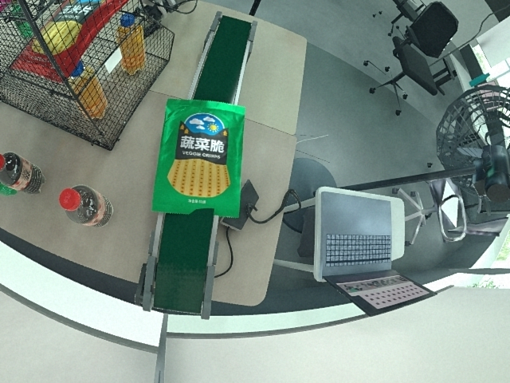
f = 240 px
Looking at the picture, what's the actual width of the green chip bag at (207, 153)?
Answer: 14.5 cm.
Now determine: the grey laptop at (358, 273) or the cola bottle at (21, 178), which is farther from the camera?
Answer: The grey laptop.
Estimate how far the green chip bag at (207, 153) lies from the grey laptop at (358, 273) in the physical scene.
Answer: 66.3 cm.
